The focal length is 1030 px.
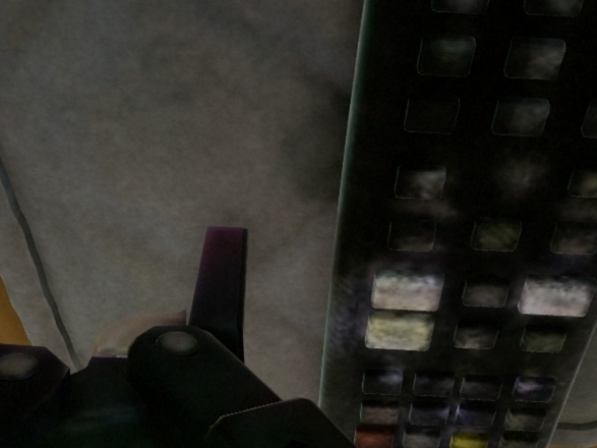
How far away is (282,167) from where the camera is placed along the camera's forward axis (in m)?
0.17

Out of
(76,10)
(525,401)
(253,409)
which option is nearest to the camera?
(253,409)

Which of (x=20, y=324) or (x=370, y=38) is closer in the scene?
(x=370, y=38)

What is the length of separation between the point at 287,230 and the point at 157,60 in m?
0.04

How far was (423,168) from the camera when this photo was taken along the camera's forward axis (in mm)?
142

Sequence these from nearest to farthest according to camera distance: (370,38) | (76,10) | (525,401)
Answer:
(370,38) < (76,10) < (525,401)

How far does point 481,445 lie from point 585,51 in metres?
0.09

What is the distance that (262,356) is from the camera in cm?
20.6

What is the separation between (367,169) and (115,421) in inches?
1.98

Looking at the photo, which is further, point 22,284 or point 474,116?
point 22,284

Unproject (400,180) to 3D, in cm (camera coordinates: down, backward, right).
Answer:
(-0.6, -14.3, 1.4)

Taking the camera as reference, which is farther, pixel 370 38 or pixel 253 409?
pixel 370 38

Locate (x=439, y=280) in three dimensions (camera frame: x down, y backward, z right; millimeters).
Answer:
(9, -157, 22)

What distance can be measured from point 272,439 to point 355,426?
0.09 m

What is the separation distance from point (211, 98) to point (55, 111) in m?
0.03

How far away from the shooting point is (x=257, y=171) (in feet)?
0.57

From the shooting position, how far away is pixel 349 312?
0.17 m

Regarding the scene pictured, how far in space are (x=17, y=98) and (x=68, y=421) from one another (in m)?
0.07

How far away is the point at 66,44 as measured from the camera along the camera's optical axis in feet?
0.51

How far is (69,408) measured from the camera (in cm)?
11.8

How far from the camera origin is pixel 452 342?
17.1 centimetres

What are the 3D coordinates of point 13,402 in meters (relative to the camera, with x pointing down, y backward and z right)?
(0.019, -0.111, -0.031)

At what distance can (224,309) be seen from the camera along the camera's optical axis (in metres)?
0.14
